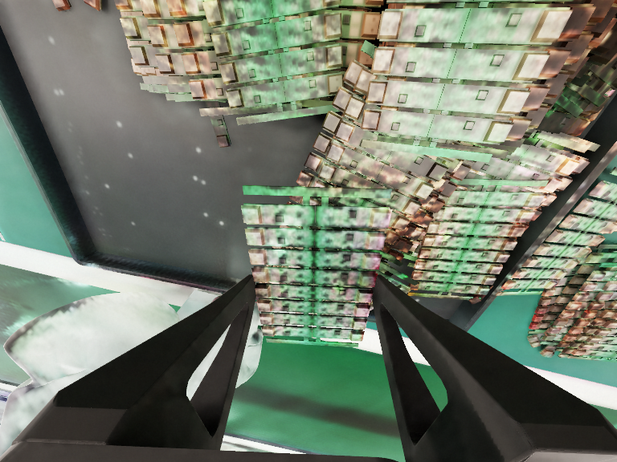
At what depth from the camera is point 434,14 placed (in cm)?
8.4

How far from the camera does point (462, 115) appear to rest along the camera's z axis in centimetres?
10.0

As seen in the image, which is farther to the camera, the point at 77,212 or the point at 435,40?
the point at 77,212

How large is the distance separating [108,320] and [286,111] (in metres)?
0.233

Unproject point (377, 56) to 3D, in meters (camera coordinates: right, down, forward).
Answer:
(0.031, -0.078, 0.094)

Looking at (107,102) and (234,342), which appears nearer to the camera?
(234,342)

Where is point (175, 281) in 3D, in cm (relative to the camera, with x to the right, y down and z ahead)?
(-13.6, 5.1, 21.5)

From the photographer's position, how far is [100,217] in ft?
0.690

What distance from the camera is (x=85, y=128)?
0.168 meters

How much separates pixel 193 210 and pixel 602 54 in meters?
0.260

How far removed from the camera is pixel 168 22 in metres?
0.114

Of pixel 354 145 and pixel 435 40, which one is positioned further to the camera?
pixel 354 145

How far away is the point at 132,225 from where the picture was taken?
0.691ft

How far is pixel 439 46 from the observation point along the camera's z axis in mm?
90

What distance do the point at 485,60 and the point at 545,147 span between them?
8.8 centimetres

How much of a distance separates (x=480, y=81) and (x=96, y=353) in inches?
11.81

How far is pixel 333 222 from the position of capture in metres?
0.095
